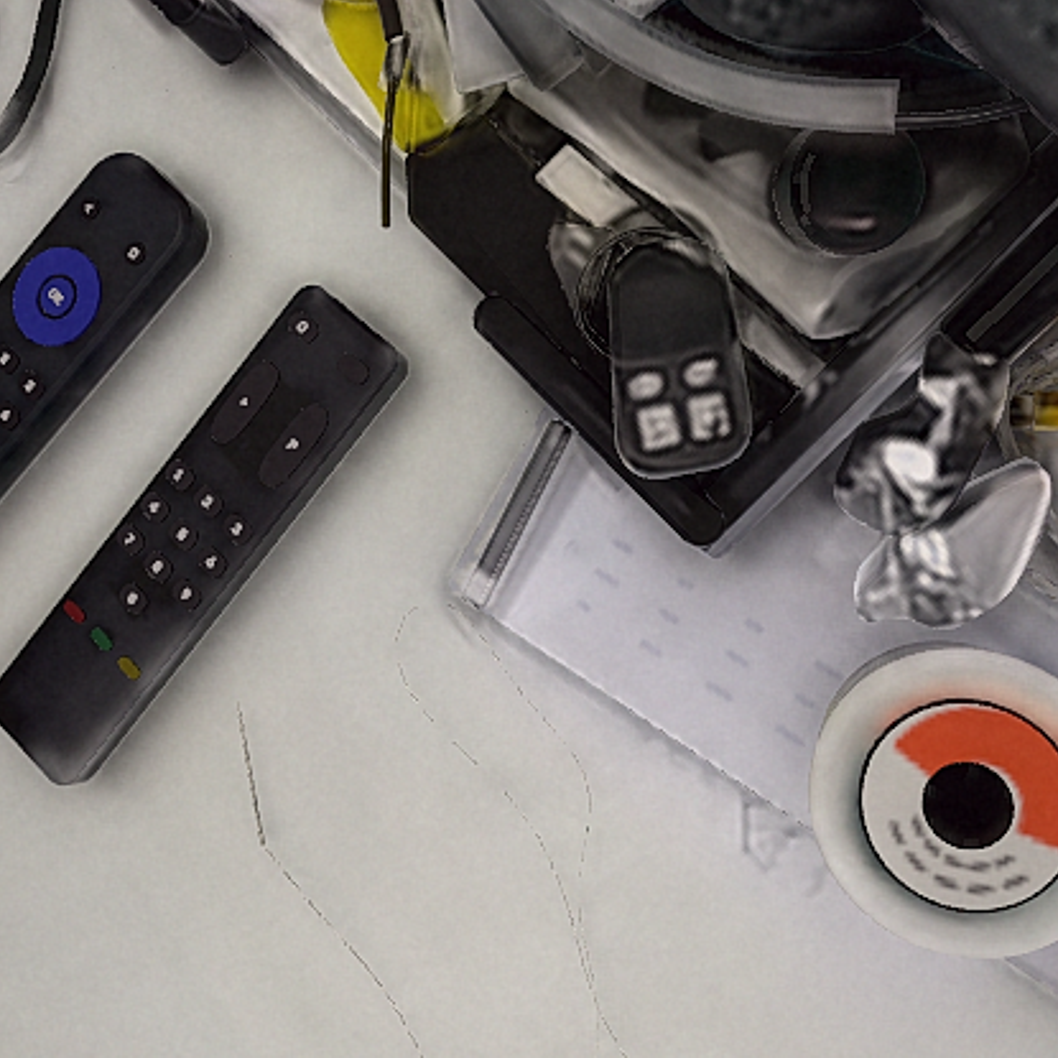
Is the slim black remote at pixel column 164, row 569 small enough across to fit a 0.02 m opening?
No

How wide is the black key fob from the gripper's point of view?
Around 0.029 m across.

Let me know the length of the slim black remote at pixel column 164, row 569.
It comes to about 0.141 m.

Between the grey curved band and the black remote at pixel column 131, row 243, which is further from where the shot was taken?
The black remote is the farther one.

